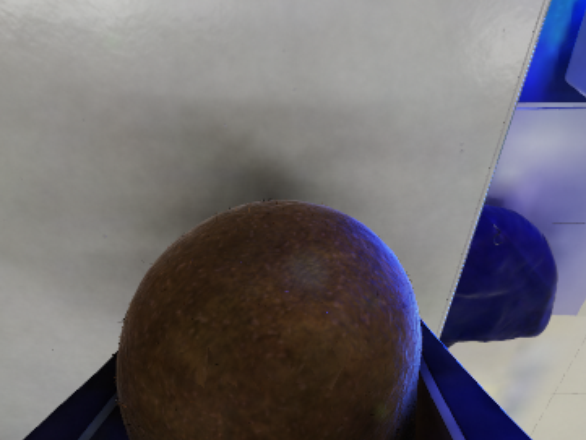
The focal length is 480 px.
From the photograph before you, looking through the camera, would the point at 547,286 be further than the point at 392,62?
Yes

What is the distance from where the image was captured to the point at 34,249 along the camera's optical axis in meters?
0.129

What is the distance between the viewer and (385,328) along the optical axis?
7.4cm

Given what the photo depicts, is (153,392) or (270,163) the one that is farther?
(270,163)

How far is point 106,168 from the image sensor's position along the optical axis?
0.115m

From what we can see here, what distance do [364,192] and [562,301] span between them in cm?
124.5

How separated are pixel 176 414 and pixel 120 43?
2.85 inches

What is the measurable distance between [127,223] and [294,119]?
5.1 cm

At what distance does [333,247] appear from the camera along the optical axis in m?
0.078

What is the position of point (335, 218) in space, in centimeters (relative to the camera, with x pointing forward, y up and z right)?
(8.5, 0.0, 0.8)

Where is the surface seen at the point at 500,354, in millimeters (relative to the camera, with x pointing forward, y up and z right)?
(1274, -367, 567)

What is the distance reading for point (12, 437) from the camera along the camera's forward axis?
180 mm

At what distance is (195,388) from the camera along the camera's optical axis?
2.64 inches

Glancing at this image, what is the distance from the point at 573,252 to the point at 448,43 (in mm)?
1155

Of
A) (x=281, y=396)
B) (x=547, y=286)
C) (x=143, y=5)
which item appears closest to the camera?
(x=281, y=396)

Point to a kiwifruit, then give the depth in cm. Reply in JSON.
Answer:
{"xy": [241, 309], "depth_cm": 6.9}

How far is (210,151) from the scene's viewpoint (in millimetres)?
112

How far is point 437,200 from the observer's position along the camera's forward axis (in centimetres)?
11.9
